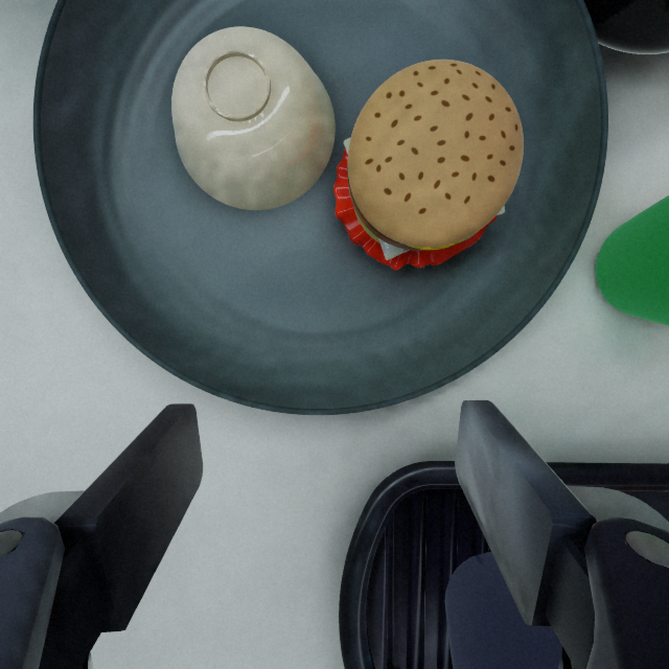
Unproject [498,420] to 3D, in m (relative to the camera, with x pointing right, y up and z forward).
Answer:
(0.033, -0.018, 0.074)

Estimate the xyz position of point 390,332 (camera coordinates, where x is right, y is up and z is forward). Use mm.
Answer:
(30, 1, 192)

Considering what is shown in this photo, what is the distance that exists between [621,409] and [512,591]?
0.189m

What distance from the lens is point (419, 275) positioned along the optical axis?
0.191 metres

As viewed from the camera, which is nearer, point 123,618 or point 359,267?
point 123,618

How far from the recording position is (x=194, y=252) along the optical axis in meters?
0.190

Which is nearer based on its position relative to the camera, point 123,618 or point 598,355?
point 123,618

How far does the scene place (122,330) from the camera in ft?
0.530

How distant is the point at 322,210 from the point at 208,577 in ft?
0.696

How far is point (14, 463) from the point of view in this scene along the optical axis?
20.2cm

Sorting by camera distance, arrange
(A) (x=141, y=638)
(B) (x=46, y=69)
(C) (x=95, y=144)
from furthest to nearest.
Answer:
(A) (x=141, y=638)
(C) (x=95, y=144)
(B) (x=46, y=69)

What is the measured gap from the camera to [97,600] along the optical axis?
0.052 meters

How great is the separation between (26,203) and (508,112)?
0.236 m

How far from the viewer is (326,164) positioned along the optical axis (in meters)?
0.187

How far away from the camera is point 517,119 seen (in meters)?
0.130

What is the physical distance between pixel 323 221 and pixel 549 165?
115 mm

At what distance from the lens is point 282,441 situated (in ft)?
0.662
